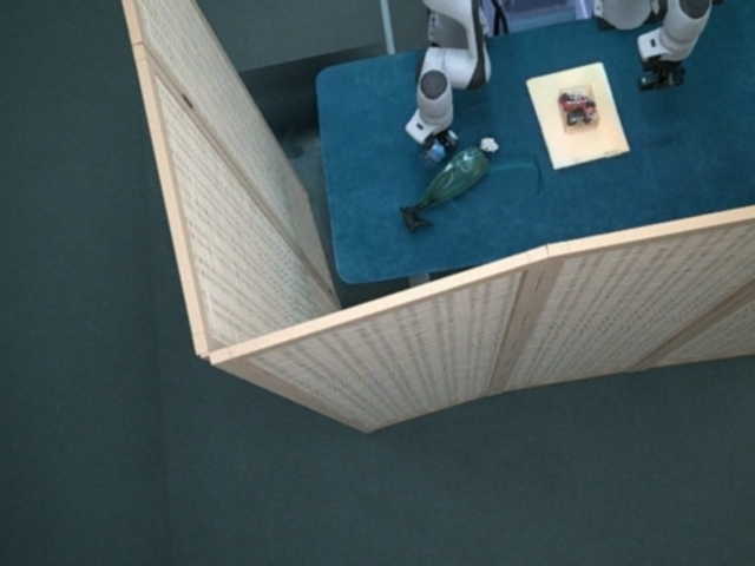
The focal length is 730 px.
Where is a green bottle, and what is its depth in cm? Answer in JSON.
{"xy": [471, 168], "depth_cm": 203.3}
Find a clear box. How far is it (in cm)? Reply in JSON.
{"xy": [575, 105], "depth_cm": 204.4}
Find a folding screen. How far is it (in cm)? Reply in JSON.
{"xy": [304, 350], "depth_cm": 117.7}
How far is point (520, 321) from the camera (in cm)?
142.1
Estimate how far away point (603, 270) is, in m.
1.189
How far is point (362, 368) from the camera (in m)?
1.473
